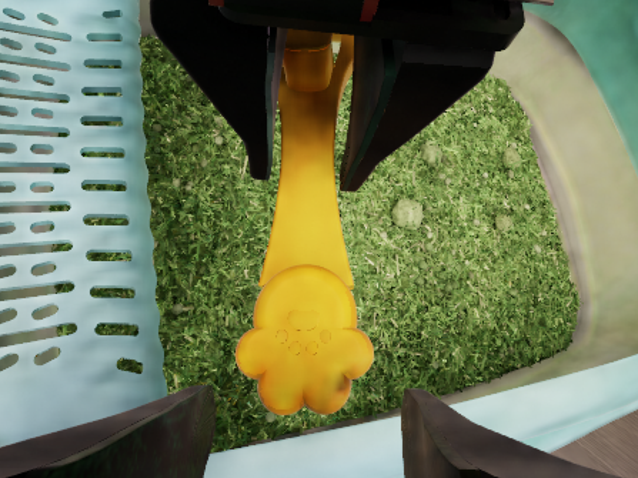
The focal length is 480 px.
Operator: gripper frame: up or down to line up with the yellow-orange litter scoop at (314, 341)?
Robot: down
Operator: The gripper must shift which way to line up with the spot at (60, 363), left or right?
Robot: left
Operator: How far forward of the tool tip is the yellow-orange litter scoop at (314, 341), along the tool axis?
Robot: about 0.023 m
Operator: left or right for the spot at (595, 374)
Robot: right
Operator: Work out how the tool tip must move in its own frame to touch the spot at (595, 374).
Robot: 0.118 m right, 0.081 m down, 0.071 m forward
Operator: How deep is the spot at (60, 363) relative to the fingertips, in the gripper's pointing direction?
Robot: about 0.053 m
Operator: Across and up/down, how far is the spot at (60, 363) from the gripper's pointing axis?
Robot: 0.101 m left, 0.054 m down
